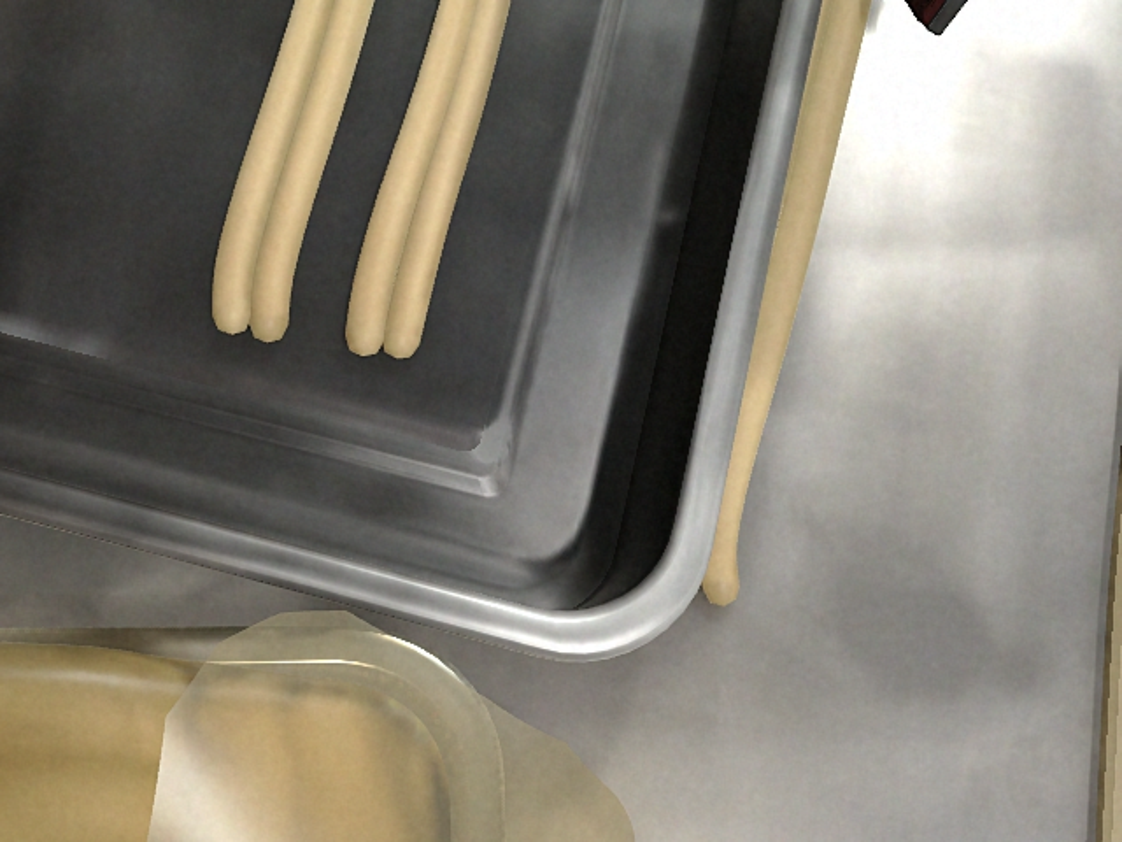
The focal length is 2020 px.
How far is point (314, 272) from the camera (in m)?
0.558
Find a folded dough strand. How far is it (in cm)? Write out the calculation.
Position in the image: (314, 51)
Edge pixels: (245, 151), (322, 172)
Size in the image = sqrt((322 - 245)^2 + (172 - 151)^2) = 80 px
Real size ≈ 2.2 cm
Distance from the camera = focal length * real size / size in the image = 2020 * 2.2 / 80 = 55.5 cm
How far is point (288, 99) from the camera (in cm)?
56.2
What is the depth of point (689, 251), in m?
0.567
